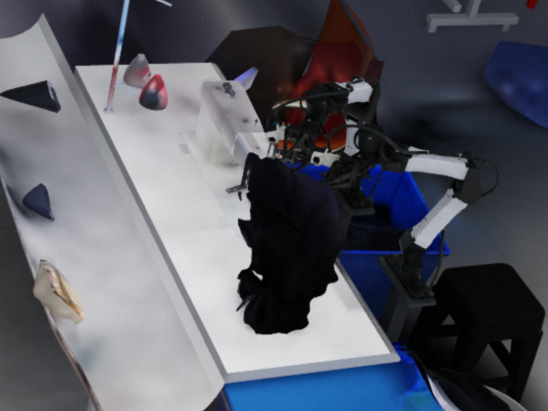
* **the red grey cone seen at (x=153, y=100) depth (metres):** 4.5
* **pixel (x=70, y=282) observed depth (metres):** 4.2
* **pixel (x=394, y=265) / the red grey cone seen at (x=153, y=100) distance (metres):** 0.9
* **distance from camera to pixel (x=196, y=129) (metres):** 4.6
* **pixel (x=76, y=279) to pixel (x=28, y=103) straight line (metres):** 0.7
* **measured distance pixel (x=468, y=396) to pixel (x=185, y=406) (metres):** 0.9
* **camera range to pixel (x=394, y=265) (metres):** 4.3
